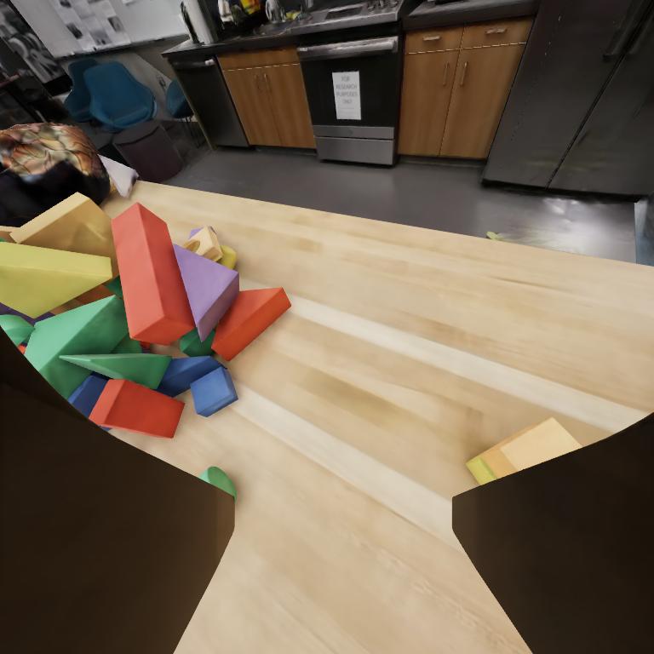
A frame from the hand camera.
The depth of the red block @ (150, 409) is 238 mm.
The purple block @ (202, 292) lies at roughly 249 mm from the camera.
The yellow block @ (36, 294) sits 216 mm from the camera.
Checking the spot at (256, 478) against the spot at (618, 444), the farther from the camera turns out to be the spot at (256, 478).
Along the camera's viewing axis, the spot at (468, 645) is 157 mm out.
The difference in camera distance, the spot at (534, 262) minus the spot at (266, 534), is 91 mm.
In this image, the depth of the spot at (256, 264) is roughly 384 mm.
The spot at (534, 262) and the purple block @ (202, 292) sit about 377 mm from each other.
